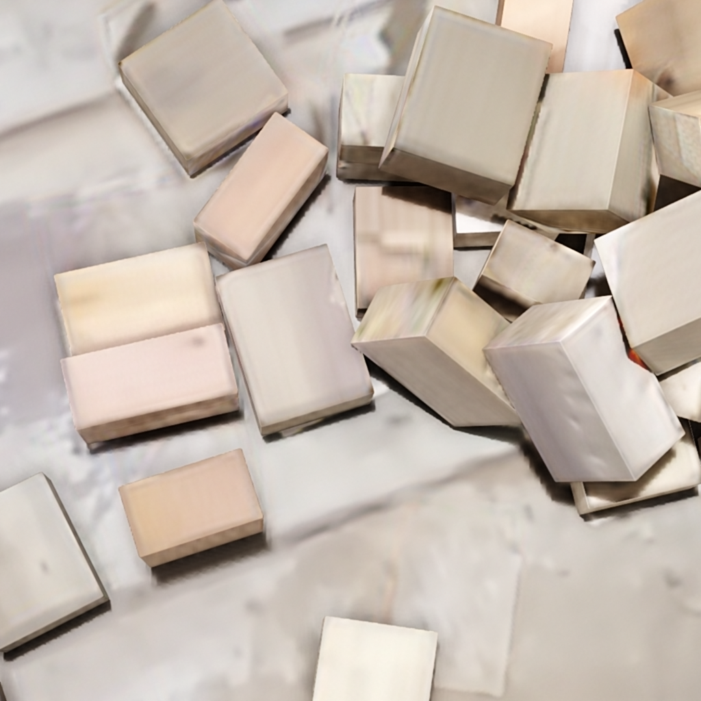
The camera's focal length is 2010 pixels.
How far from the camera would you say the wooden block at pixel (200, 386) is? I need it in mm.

~412 mm

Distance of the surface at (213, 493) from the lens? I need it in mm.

~398 mm

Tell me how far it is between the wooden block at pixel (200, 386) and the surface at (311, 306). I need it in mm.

~31 mm

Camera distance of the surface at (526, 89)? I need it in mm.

~405 mm

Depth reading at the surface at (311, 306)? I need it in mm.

~426 mm

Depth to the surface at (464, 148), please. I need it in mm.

~401 mm

